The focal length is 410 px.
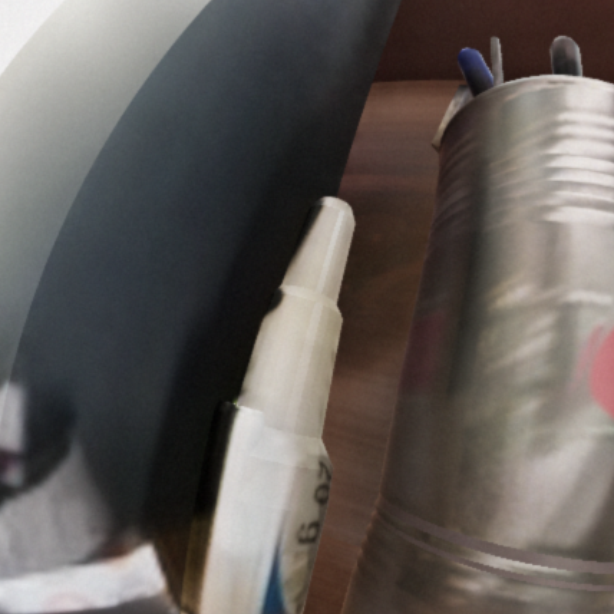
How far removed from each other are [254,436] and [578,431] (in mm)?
59

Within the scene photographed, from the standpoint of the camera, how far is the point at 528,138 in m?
0.081

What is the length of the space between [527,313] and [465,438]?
25mm

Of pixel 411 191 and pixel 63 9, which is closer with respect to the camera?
pixel 63 9

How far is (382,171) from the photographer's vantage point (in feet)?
0.843

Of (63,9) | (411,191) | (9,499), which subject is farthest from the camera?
(411,191)

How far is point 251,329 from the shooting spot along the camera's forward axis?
0.287 feet

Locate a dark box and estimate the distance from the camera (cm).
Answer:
(50, 491), 4.8 cm

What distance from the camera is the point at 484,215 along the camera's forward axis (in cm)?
8.3

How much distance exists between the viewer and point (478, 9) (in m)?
0.201

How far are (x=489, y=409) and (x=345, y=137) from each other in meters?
0.087

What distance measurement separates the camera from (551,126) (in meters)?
0.078

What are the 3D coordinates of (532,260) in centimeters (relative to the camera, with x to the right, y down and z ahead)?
(4.2, -1.0, 7.0)

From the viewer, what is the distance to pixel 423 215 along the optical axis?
0.231m

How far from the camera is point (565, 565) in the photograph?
0.048 m

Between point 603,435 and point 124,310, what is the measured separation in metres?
0.078

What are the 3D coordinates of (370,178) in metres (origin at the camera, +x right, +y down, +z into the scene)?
(0.039, -0.084, 0.258)

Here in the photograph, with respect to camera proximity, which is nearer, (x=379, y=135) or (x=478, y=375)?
(x=478, y=375)

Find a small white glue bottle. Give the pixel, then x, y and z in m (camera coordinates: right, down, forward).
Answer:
(234, 583), at (-0.016, 0.053, 0.067)
